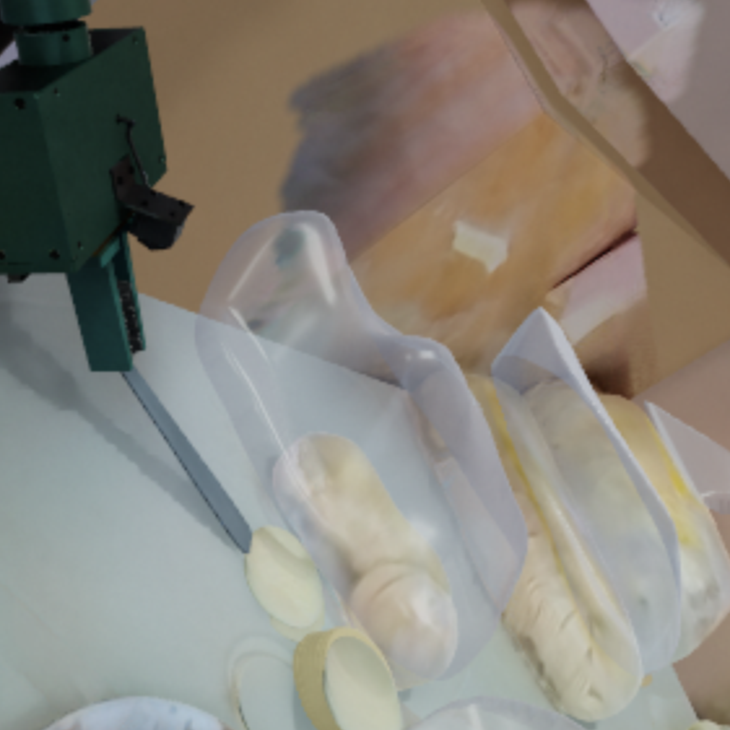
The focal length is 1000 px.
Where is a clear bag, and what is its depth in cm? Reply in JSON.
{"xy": [307, 422], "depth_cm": 71.0}
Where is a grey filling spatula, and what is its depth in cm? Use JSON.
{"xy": [162, 416], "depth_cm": 60.4}
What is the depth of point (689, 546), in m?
1.024
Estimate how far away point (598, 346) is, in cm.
106.6
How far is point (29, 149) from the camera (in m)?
0.453
